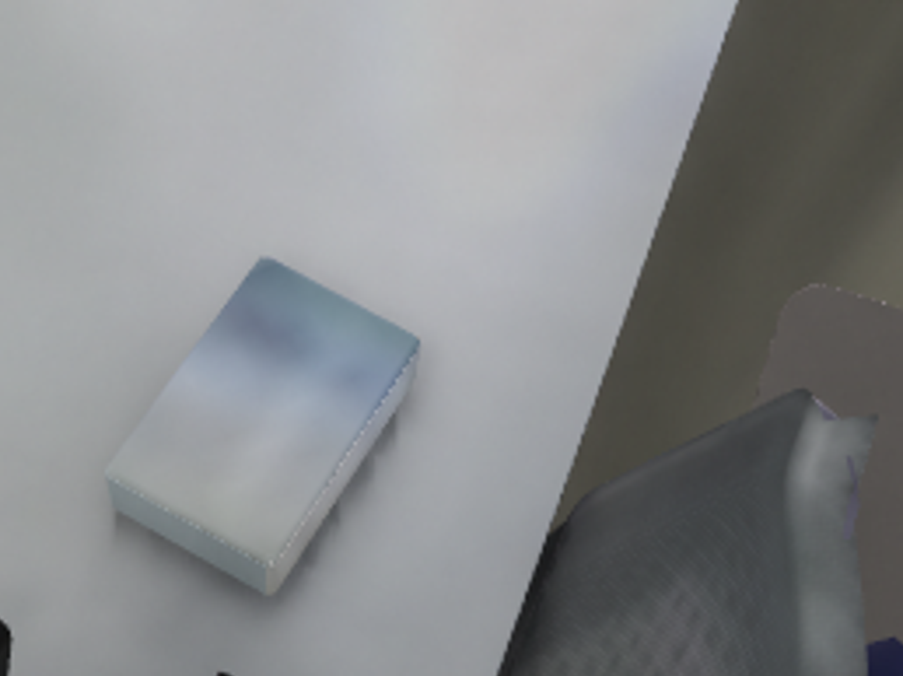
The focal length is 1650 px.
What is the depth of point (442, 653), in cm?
67.4
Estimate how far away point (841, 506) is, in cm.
54.5
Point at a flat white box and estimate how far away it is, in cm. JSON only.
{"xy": [211, 457], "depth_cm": 66.2}
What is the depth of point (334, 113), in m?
0.779
